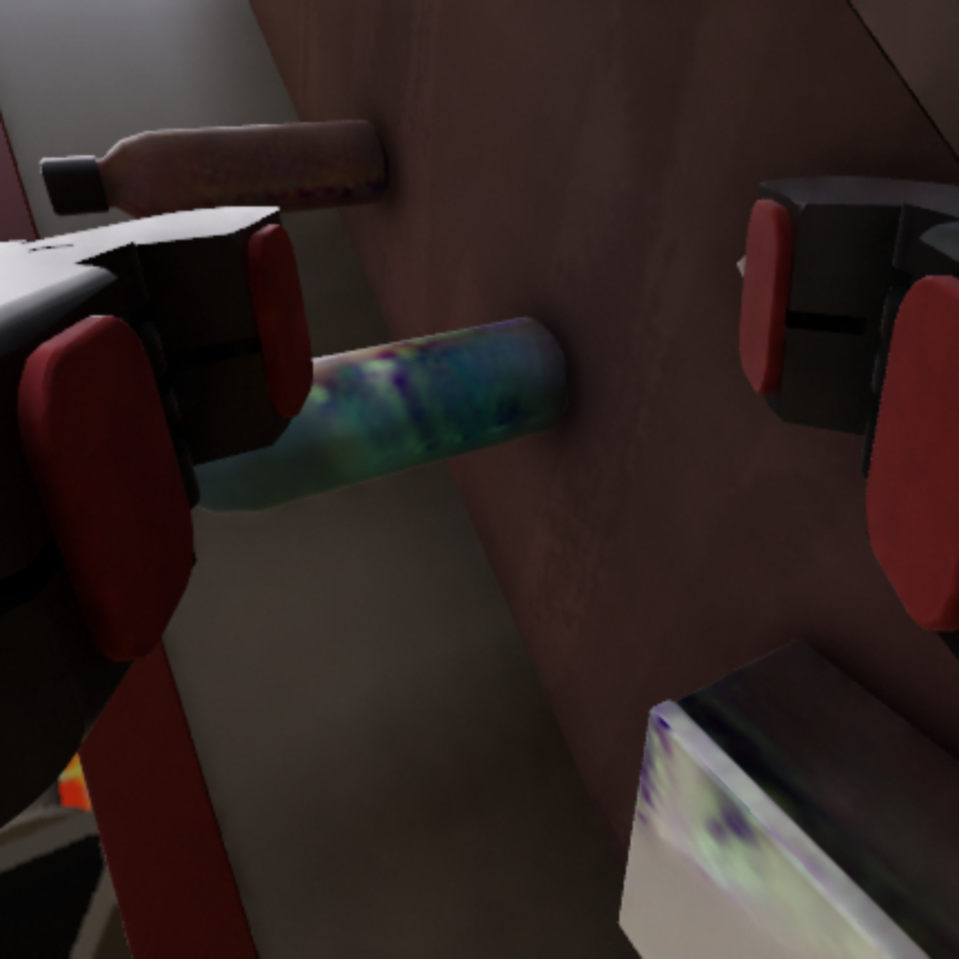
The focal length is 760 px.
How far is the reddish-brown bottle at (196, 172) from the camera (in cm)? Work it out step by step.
True span ≈ 14.8 cm
Endpoints: (44, 181), (388, 162)
Apparent span = √((388 - 44)² + (181 - 162)²) = 345 px
Depth = focal length · true span / apparent span = 760 · 14.8 / 345 = 32.6 cm
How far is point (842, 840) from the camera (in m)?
0.164
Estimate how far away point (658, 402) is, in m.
0.245
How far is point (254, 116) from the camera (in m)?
0.467
